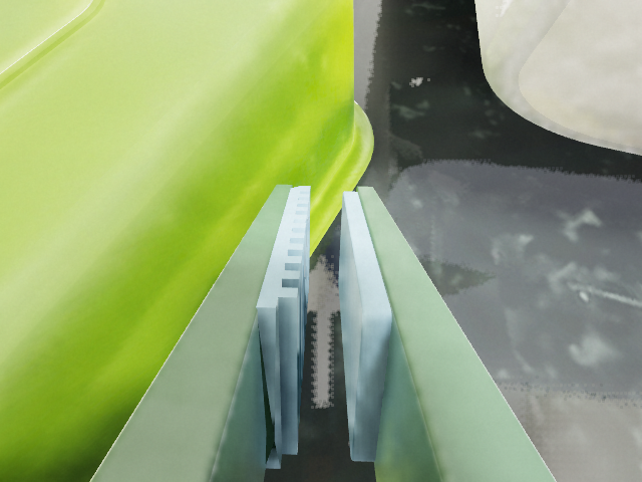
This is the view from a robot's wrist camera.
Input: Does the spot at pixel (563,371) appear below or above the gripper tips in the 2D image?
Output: below
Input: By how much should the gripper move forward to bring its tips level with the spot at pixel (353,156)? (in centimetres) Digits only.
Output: 6.0
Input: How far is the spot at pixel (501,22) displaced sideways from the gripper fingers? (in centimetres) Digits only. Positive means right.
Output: 3.4
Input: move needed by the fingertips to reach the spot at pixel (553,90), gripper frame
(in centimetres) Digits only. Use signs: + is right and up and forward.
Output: [4.8, 3.1, 0.7]
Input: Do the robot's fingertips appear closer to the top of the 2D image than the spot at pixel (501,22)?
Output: no
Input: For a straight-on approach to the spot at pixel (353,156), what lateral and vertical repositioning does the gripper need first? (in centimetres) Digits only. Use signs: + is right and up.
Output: [1.1, 0.7]
